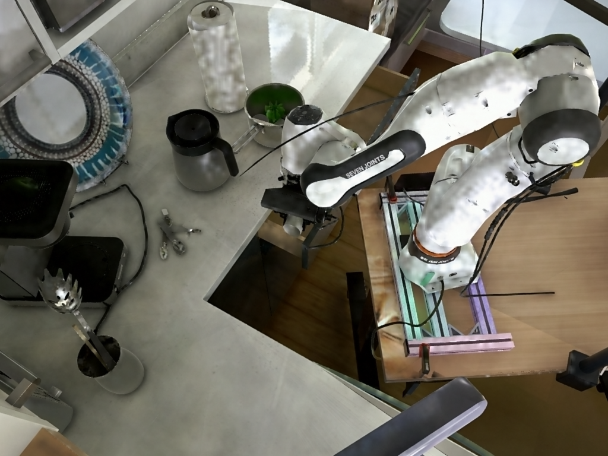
Which is nearer in depth, pixel (15, 173) or the paper towel roll seen at (218, 82)? pixel (15, 173)
How far does the camera sit from pixel (103, 46) in metres? Leave out the unit. 1.34
i need the depth for pixel (225, 86)
(in metres) Leave out the unit. 1.33
